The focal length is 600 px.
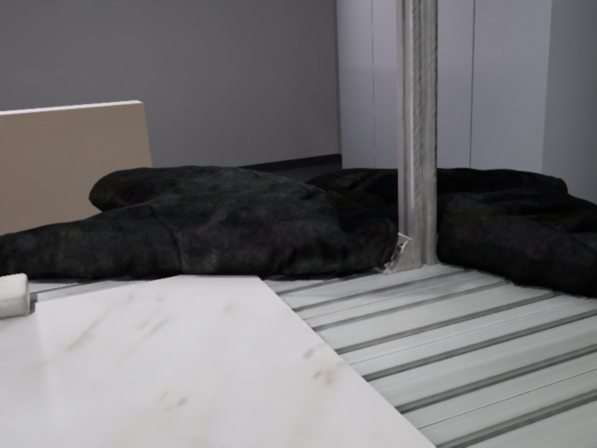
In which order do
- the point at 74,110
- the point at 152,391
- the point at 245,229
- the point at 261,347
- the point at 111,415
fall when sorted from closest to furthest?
the point at 111,415
the point at 152,391
the point at 261,347
the point at 245,229
the point at 74,110

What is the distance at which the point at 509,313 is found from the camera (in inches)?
20.59

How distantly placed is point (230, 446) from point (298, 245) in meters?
0.264

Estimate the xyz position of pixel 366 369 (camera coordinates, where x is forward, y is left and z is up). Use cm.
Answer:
(44.7, -5.1, -10.9)

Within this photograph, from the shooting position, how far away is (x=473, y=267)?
62.0cm

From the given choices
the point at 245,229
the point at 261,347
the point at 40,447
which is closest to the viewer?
the point at 40,447

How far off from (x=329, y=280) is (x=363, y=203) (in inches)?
6.72

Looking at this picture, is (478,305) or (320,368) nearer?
(320,368)

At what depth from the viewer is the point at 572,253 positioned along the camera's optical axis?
21.13 inches

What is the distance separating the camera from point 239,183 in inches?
30.40

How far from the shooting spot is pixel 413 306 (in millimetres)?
559

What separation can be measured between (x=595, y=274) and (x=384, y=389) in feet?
0.785

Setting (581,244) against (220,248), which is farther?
(220,248)

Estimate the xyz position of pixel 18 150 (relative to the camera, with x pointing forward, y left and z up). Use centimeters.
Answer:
(164.9, 77.7, 20.4)

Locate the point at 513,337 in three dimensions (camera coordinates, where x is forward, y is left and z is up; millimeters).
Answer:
(492, -178, -94)

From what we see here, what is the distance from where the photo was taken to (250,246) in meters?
0.604

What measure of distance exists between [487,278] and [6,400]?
0.442 meters

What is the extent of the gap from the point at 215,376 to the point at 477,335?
0.215 m

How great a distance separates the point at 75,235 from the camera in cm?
62.4

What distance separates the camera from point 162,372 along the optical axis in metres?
0.450

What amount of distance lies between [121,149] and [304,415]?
4.937 feet

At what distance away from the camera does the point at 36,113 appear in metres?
1.645
